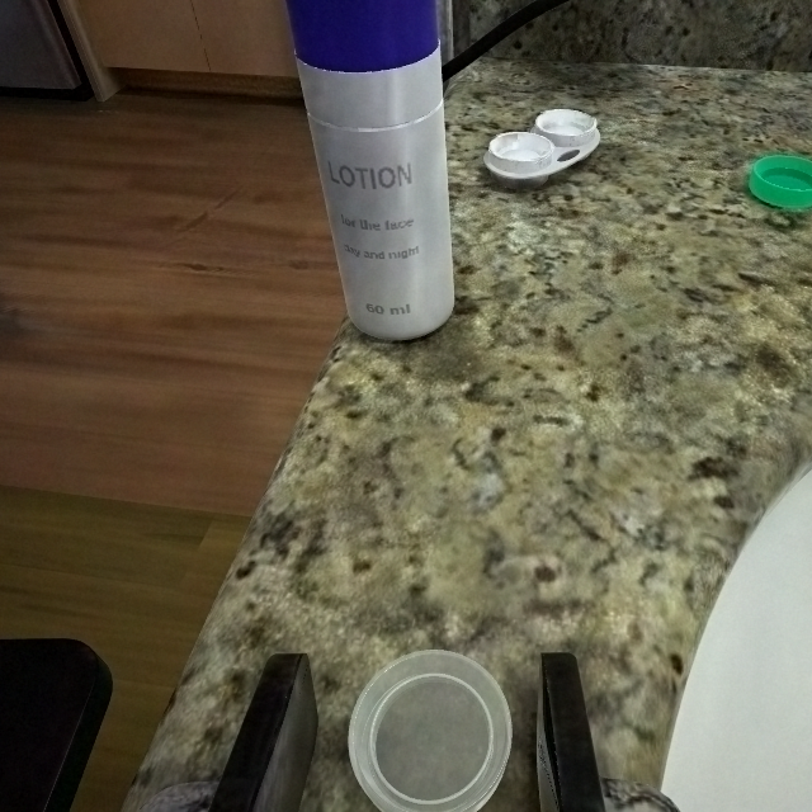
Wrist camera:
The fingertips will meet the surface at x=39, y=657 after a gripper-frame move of 16 cm left, 9 cm down and 11 cm forward.
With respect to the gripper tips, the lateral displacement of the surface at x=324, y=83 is 3 cm left.
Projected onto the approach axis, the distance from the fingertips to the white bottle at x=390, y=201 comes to 8 cm.
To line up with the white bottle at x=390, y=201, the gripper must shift left.
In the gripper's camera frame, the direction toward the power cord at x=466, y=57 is up.
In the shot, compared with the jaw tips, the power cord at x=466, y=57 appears higher.
